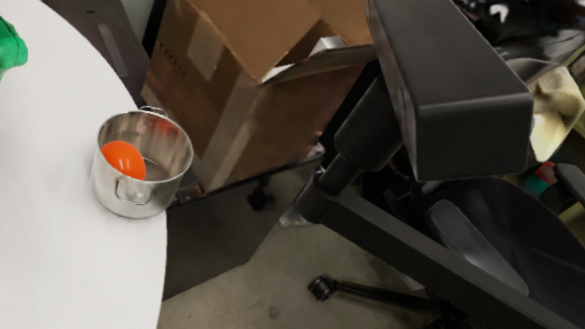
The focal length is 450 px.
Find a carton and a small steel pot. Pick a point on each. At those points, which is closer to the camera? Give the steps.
Carton: at (273, 80), depth ≈ 62.0 cm
Small steel pot: at (160, 160), depth ≈ 51.2 cm
Depths: 51.2 < 62.0
Answer: small steel pot
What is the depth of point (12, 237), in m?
0.401
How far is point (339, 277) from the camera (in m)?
1.390
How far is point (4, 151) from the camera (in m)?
0.459
